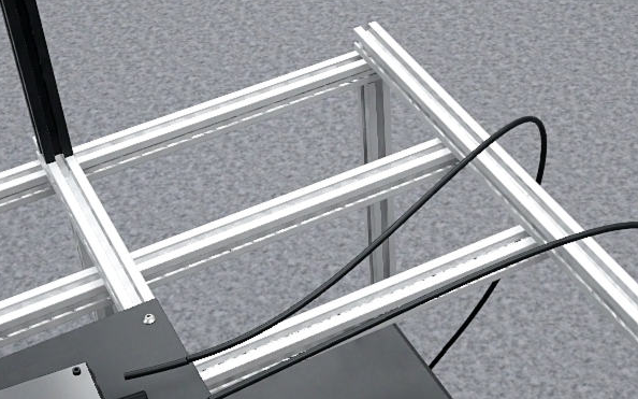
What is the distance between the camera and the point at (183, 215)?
1.73 meters
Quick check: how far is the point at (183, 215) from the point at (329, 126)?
0.27 meters
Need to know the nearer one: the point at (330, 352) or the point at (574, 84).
The point at (330, 352)
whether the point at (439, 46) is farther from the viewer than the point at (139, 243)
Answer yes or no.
Yes
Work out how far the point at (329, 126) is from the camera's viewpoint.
1.86 meters
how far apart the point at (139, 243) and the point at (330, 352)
0.68 meters
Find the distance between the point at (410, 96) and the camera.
0.93 meters
